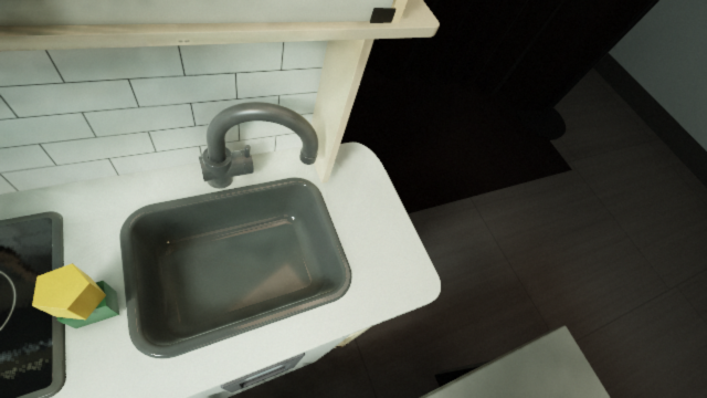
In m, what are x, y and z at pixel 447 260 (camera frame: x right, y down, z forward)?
(0.308, 0.200, 1.123)

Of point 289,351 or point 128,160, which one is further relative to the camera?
point 128,160

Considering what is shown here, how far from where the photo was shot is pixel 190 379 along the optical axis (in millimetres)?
339

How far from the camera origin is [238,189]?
0.451 meters

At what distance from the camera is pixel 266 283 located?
1.520ft

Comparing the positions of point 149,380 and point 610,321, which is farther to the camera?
point 610,321

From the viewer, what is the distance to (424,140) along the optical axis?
1370mm

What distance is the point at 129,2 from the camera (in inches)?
7.44

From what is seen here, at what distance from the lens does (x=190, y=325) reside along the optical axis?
1.367ft

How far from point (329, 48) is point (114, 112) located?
230mm

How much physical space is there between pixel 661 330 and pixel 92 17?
1.650 meters

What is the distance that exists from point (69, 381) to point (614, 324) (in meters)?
1.427

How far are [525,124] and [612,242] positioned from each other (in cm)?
60.2

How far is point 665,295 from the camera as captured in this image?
4.146 ft

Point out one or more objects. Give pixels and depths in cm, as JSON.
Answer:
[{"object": "yellow block", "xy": [71, 296], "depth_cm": 28.4}, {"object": "faucet", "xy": [255, 111], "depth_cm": 35.2}, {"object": "green block", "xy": [109, 305], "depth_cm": 33.1}]

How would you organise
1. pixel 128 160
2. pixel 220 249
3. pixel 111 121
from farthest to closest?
pixel 220 249, pixel 128 160, pixel 111 121

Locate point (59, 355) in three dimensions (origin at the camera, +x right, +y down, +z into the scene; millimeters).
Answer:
(-275, 146, 322)

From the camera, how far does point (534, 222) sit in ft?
4.245
